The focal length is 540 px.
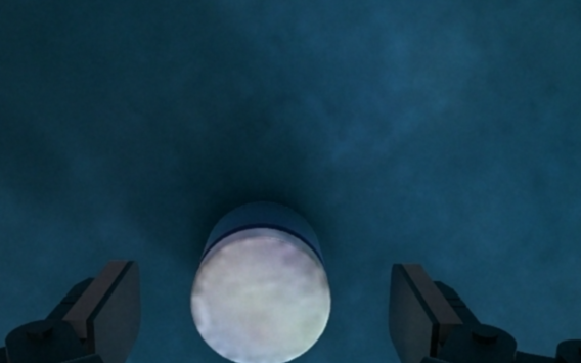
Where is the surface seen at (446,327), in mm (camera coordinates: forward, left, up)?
(114, -33, -31)

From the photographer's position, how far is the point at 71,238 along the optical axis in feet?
0.594

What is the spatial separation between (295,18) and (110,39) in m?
0.057

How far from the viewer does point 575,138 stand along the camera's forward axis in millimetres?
179

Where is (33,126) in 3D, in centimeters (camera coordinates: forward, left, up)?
(17.2, 8.3, 1.8)

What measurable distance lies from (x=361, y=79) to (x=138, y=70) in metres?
0.070

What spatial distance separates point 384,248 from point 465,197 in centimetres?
3.2

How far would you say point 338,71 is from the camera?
171mm

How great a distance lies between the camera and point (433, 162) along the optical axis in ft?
0.588

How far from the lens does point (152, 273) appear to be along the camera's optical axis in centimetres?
18.5

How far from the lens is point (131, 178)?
0.581 feet

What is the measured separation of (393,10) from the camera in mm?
168

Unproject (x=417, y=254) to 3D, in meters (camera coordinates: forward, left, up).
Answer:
(0.186, -0.044, -0.025)

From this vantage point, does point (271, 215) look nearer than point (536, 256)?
Yes

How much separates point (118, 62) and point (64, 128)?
0.091ft

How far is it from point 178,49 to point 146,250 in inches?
2.66

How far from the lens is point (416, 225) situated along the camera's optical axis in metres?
0.184

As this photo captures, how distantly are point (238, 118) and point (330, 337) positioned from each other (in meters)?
0.084

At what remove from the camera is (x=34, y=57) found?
6.58 inches

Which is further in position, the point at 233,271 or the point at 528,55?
the point at 528,55
